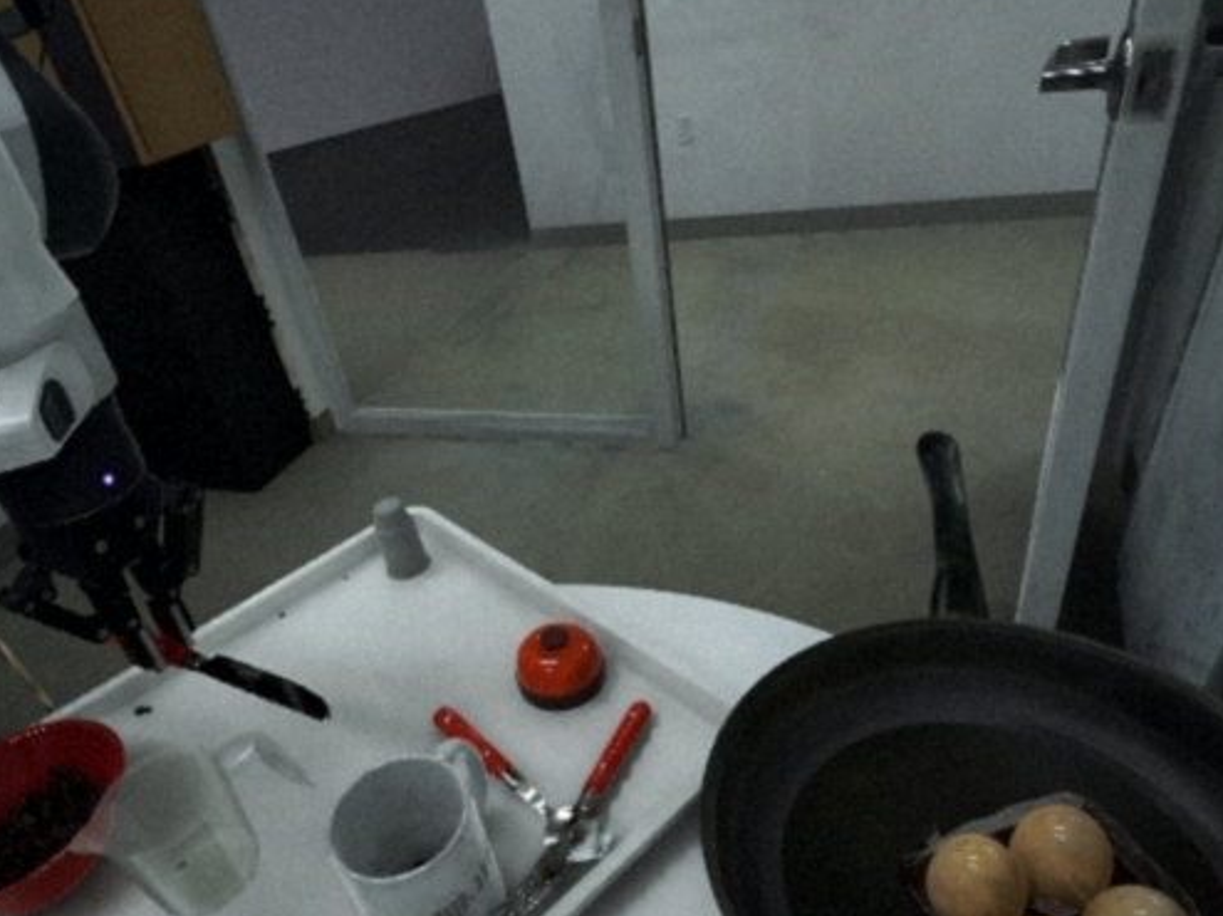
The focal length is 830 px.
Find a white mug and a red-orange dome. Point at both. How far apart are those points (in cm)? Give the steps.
White mug: pixel (394, 897), depth ≈ 43.0 cm
Red-orange dome: pixel (545, 652), depth ≈ 61.8 cm
Offset across the image ≈ 12.7 cm
Depth offset = 61.8 - 43.0 = 18.8 cm
Straight-line distance = √(offset across the image² + depth offset²) = √(12.7² + 18.8²) = 22.7 cm
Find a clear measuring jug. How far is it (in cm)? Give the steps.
Position in the image: (186, 798)
Opposite edges: (131, 766), (259, 856)
Size in pixels = √((259 - 131)² + (856 - 766)²) = 156 px
Real size ≈ 10.2 cm
Distance from the camera = focal length × real size / size in pixels = 830 × 10.2 / 156 = 54.3 cm
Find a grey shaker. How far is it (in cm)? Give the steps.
Position in the image: (397, 528)
Opposite edges: (380, 502), (414, 576)
Size in pixels = √((414 - 380)² + (576 - 502)²) = 81 px
Real size ≈ 7.8 cm
Distance from the camera = focal length × real size / size in pixels = 830 × 7.8 / 81 = 79.9 cm
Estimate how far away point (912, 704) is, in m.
0.562
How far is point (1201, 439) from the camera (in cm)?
121.1
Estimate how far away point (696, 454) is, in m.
2.245
